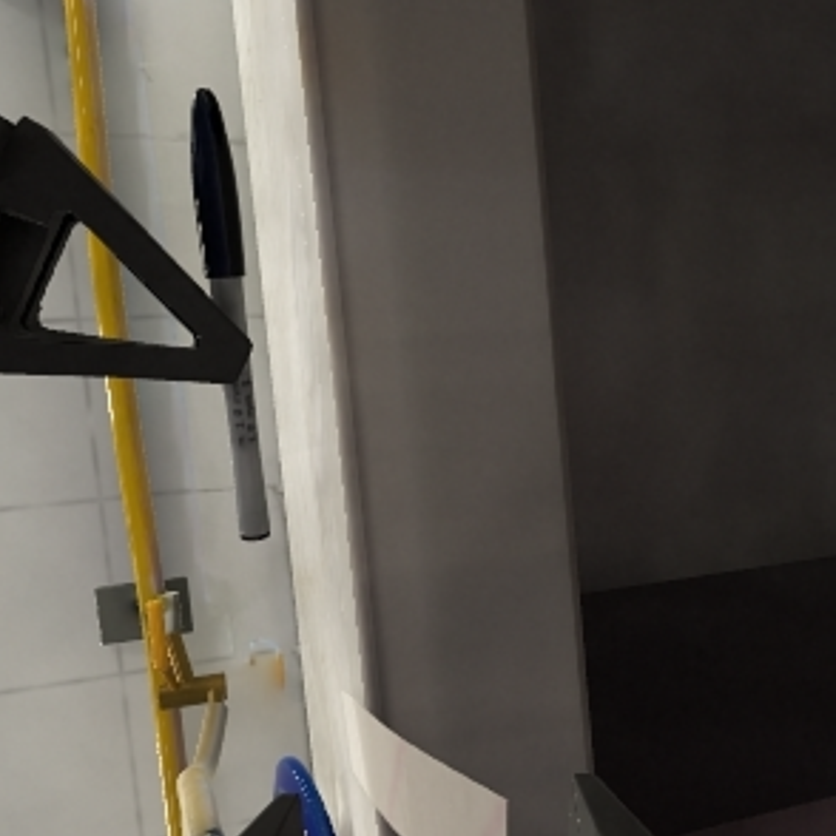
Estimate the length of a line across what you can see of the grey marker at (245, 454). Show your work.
Physical size ≈ 5.3 cm
Edges: (237, 381), (255, 539)
Size in pixels = √((255 - 237)² + (539 - 381)²) = 159 px
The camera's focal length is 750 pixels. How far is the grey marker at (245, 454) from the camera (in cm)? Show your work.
Depth = focal length · physical size / size in pixels = 750 · 5.3 / 159 = 25.0 cm
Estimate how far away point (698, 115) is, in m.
0.784
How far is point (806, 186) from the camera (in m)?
0.822
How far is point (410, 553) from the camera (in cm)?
13.8
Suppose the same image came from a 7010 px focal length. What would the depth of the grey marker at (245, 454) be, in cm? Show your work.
Depth = focal length · physical size / size in pixels = 7010 · 5.3 / 159 = 233.7 cm
